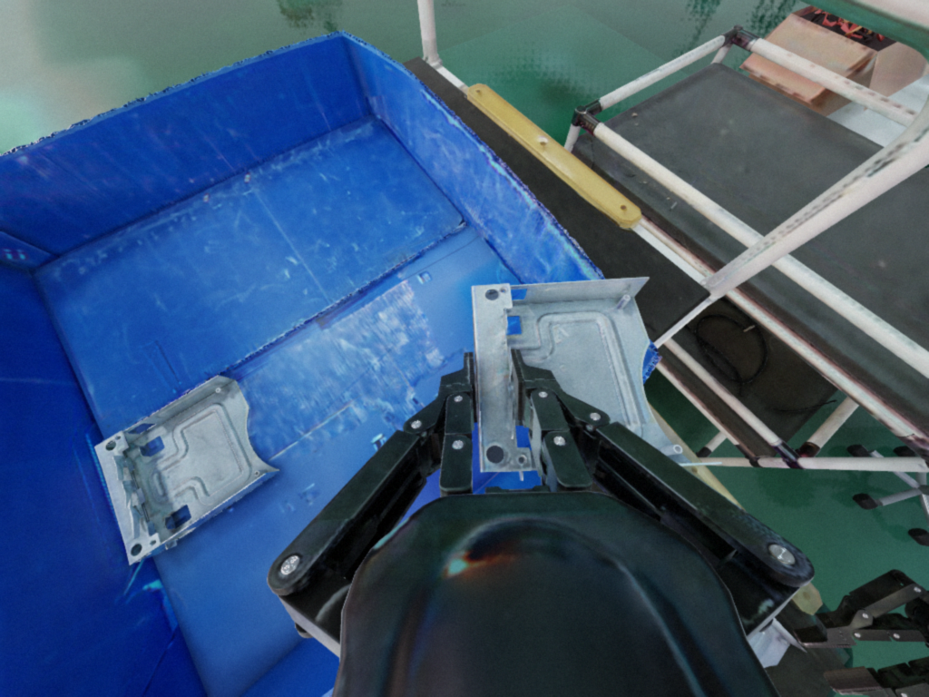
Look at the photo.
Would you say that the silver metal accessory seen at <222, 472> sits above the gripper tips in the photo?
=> no
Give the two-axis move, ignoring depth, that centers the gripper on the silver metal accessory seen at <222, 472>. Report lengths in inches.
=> 9.6 inches to the left, 5.4 inches down
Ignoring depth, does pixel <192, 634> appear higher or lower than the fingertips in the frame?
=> lower
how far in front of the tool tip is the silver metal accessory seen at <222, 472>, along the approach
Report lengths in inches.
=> 1.6 inches
